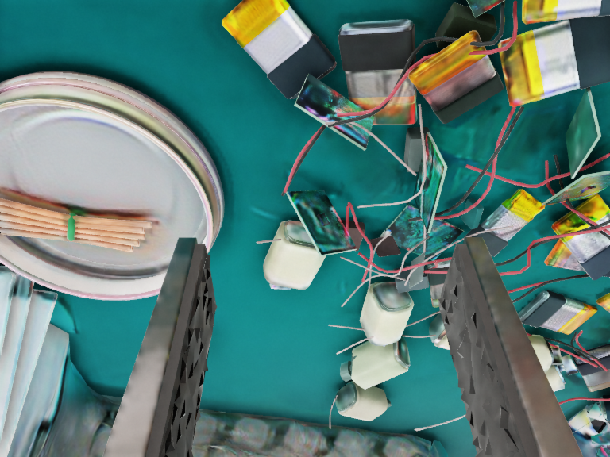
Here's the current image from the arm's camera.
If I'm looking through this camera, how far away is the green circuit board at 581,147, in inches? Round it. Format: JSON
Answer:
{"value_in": 6}
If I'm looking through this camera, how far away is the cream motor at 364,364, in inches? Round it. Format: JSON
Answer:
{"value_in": 9}
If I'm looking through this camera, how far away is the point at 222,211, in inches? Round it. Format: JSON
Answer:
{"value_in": 7}
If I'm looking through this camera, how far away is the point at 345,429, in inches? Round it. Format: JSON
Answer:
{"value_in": 12}
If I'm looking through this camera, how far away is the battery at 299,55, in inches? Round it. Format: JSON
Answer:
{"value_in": 6}
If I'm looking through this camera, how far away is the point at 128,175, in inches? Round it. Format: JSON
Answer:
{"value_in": 7}
